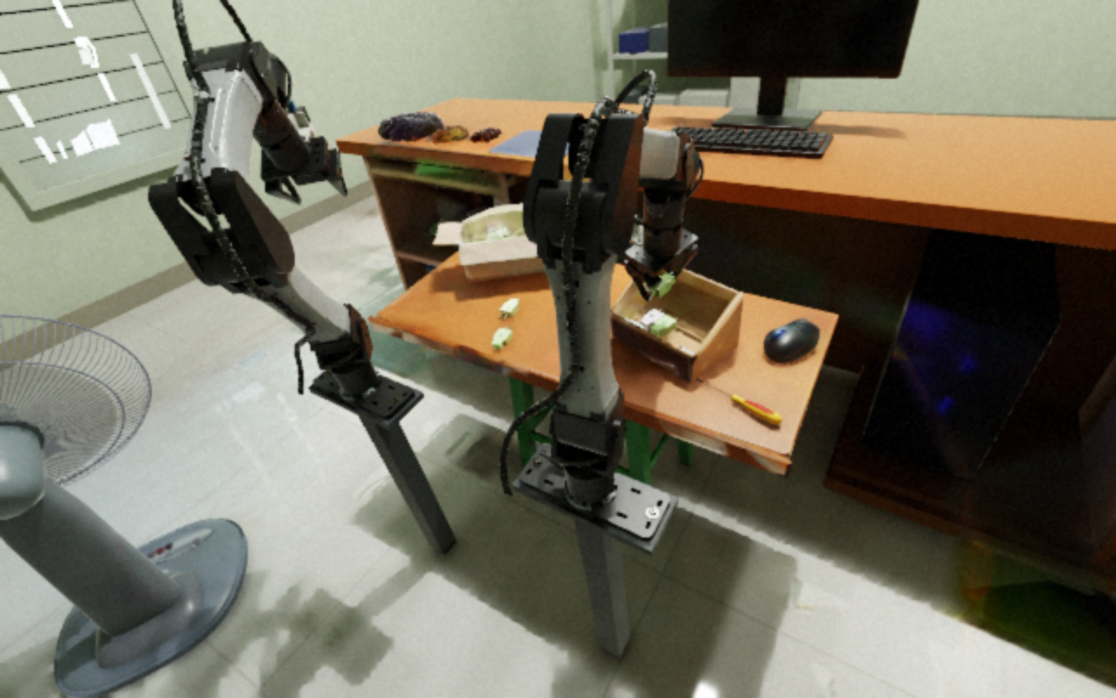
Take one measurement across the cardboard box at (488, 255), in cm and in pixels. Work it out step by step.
Actual span ~ 16.1 cm
Edges: (476, 214), (496, 279)
Span in pixels = sqrt((496 - 476)**2 + (279 - 214)**2) = 68 px
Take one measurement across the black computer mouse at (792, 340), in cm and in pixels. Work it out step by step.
Actual span ~ 10.2 cm
Edges: (765, 352), (819, 330)
Span in pixels = sqrt((819 - 765)**2 + (352 - 330)**2) = 58 px
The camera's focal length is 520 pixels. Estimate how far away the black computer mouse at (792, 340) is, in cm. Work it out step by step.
Depth = focal length * actual span / span in pixels = 520 * 10.2 / 58 = 91.4 cm
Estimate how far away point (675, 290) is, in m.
0.94
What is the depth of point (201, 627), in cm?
113.0
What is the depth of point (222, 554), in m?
1.26
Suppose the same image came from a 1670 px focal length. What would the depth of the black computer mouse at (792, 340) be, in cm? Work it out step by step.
Depth = focal length * actual span / span in pixels = 1670 * 10.2 / 58 = 293.7 cm
